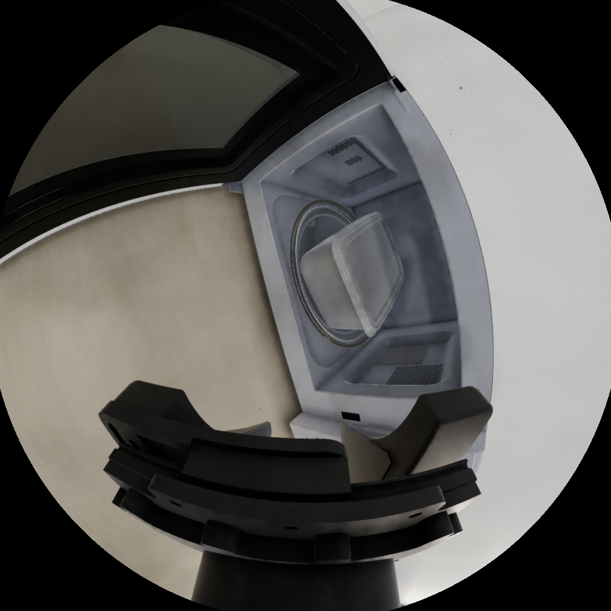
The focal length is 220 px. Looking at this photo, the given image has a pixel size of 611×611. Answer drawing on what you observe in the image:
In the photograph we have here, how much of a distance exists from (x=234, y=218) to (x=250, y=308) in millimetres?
126

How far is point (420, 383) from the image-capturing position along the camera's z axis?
0.223 meters

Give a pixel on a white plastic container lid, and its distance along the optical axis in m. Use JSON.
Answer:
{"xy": [373, 272], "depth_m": 0.278}

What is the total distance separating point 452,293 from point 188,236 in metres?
0.434

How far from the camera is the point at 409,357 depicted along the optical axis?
30.3cm

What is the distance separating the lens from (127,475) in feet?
0.080

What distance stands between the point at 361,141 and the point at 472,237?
18.0 centimetres

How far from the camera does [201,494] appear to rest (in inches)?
0.86

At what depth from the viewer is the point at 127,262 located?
16.5cm

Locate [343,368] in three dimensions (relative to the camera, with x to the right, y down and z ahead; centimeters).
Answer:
(5.7, 9.3, 30.9)

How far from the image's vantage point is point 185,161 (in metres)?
0.155

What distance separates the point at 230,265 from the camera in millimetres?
261

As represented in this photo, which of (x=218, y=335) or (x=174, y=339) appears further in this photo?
(x=218, y=335)

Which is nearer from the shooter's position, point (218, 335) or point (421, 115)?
point (421, 115)

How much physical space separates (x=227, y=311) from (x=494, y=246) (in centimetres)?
47.1

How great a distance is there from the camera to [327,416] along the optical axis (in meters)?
0.257

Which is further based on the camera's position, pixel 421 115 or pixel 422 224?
pixel 422 224

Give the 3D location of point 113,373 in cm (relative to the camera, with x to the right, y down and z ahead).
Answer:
(-18.0, 6.3, 14.1)
